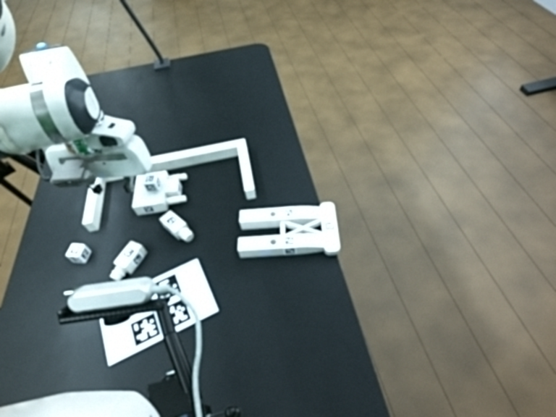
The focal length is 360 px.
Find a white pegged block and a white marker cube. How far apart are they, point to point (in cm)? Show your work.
White pegged block: at (171, 183), depth ≈ 84.6 cm
White marker cube: at (82, 255), depth ≈ 76.0 cm
Offset across the image ≈ 23.0 cm
Depth offset = 84.6 - 76.0 = 8.6 cm
Straight-line distance = √(offset across the image² + depth offset²) = √(23.0² + 8.6²) = 24.6 cm
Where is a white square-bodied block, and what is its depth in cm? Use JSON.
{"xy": [135, 252], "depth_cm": 74.1}
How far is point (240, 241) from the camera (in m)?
0.732
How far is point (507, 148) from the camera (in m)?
1.820
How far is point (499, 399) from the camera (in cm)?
117.6
